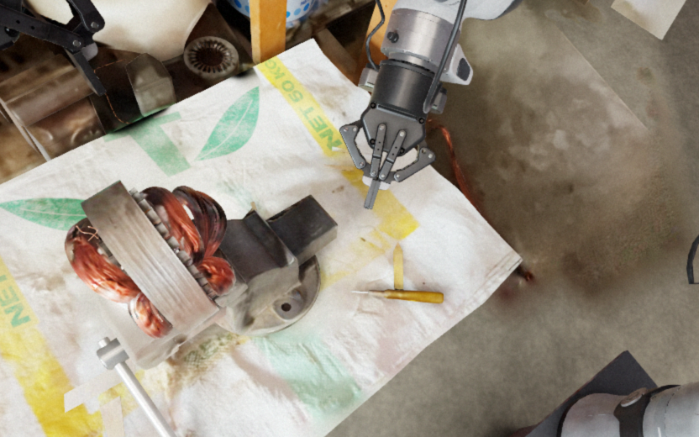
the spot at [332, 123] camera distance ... 834mm
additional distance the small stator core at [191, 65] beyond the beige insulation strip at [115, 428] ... 349mm
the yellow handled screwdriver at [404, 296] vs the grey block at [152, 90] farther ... The grey block
